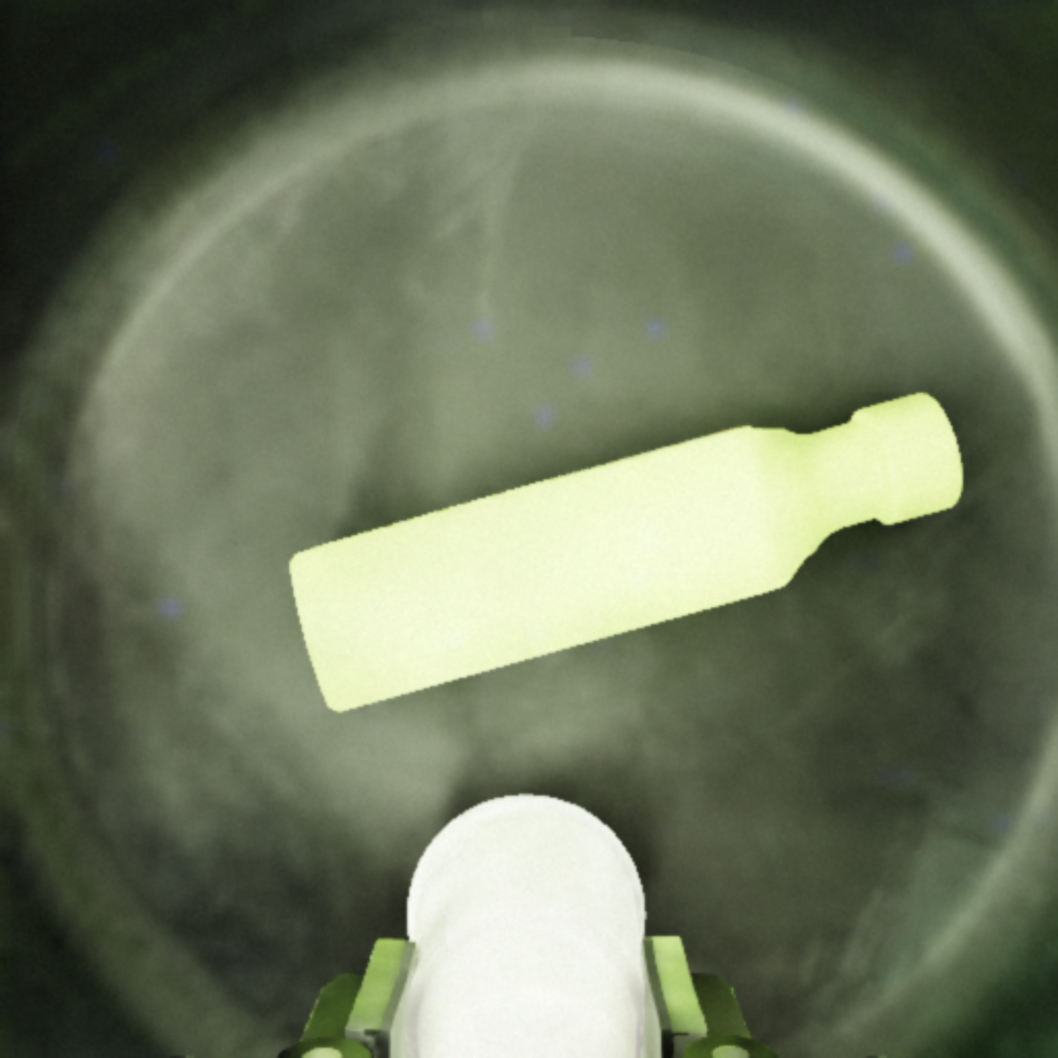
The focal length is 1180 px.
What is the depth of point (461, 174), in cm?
23.3
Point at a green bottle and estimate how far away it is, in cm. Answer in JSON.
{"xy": [507, 581], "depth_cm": 19.6}
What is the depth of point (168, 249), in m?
0.233
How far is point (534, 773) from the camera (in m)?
0.241
